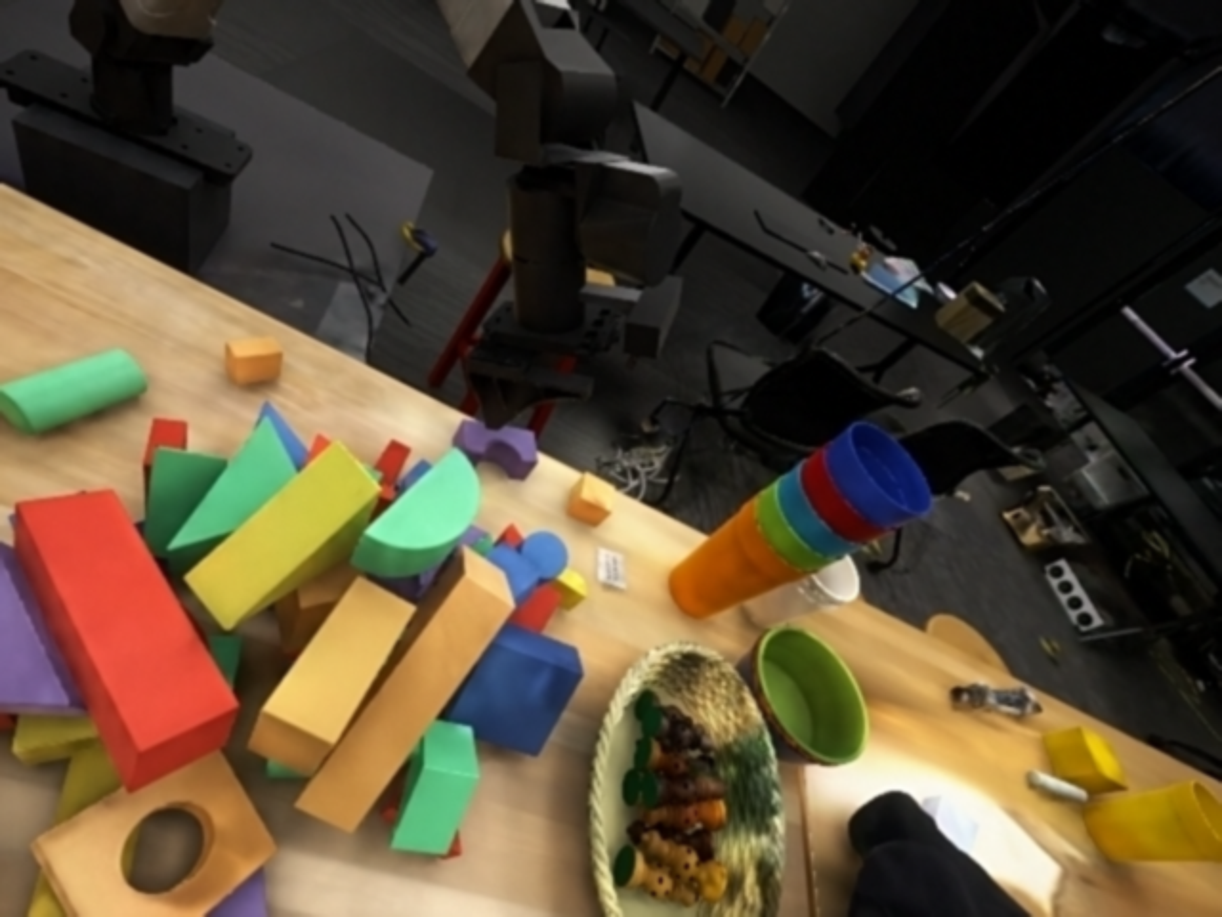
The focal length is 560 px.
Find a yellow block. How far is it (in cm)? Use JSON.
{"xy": [316, 518], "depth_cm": 29.0}
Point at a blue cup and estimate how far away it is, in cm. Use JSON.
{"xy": [869, 482], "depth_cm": 42.5}
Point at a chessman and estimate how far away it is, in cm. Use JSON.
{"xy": [716, 788], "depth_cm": 44.4}
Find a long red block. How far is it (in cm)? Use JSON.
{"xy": [149, 671], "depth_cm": 25.2}
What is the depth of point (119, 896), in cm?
26.0
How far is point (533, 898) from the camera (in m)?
0.39
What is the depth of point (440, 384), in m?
1.90
